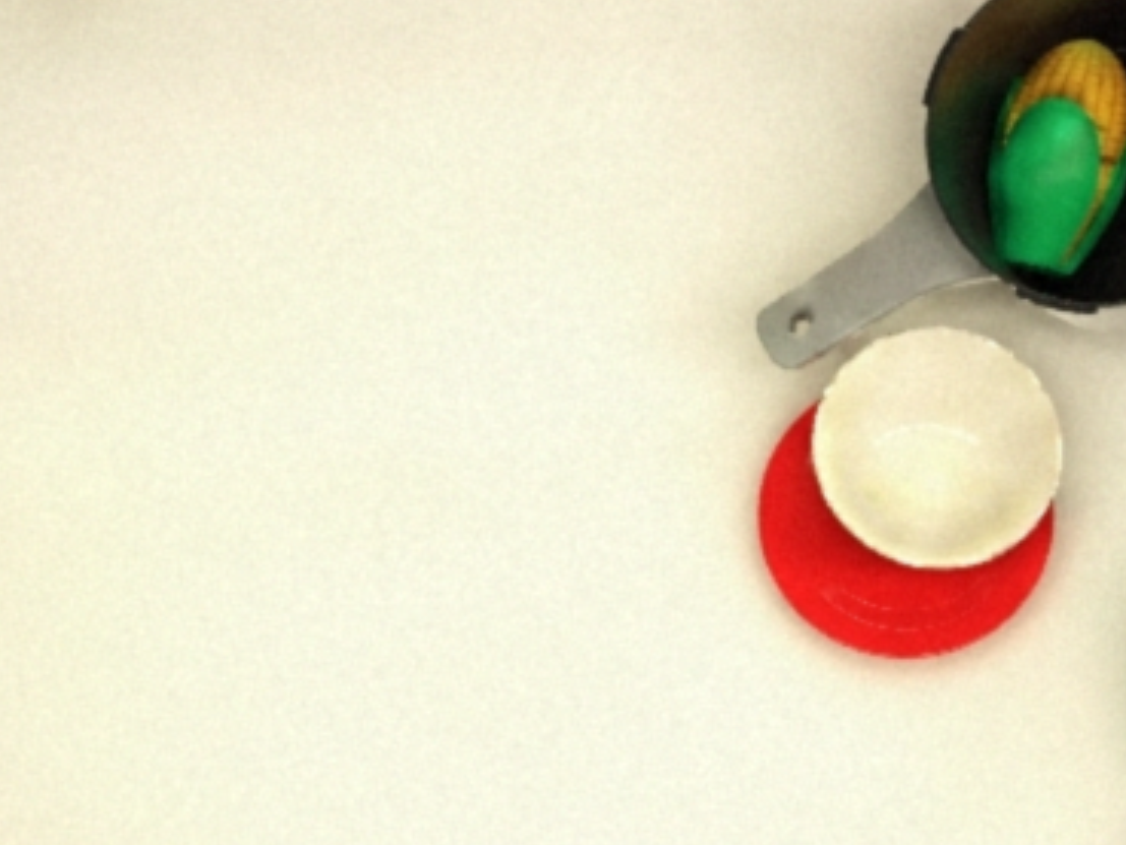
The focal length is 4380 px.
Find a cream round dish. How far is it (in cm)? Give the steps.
Pixel: (929, 410)
Endpoints: (811, 446), (1061, 446)
Size in the image = 1061 - 811 = 250 px
True size: about 8.0 cm
Depth = focal length * true size / size in the image = 4380 * 8.0 / 250 = 140.2 cm
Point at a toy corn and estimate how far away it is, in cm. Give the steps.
Pixel: (1051, 135)
Endpoints: (1023, 268), (1098, 43)
Size in the image = sqrt((1098 - 1023)^2 + (268 - 43)^2) = 237 px
True size: about 7.8 cm
Depth = focal length * true size / size in the image = 4380 * 7.8 / 237 = 144.2 cm
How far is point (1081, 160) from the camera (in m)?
1.42
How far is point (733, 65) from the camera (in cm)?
148.5
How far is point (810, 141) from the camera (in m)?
1.48
